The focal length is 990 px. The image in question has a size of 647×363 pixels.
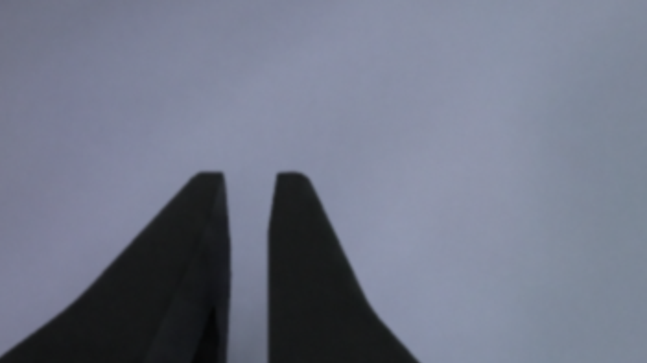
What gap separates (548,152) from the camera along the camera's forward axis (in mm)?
176

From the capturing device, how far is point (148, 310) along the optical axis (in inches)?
2.87

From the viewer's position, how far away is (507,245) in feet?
0.56

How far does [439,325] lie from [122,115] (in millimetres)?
67

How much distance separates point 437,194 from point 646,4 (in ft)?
0.18

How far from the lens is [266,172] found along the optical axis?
0.568ft

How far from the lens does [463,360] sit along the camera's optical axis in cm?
16.3

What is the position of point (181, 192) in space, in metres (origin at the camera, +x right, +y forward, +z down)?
(-0.014, 0.098, 0.001)

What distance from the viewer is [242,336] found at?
0.16 metres

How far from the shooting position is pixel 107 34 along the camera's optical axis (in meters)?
0.18

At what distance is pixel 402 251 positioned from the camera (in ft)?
0.56

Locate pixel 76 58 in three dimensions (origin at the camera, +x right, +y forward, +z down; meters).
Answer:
(-0.045, 0.179, -0.022)

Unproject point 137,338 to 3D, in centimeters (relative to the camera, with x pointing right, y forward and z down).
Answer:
(-1.3, 6.9, 1.1)

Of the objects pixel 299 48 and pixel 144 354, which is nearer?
pixel 144 354

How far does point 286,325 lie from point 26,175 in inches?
4.43

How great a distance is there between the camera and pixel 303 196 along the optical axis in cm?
9.7

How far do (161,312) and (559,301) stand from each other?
10.8 cm

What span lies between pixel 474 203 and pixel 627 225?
2.7 cm

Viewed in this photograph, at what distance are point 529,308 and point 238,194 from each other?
0.175 feet

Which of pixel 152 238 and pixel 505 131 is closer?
pixel 152 238

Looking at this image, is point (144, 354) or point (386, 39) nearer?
point (144, 354)
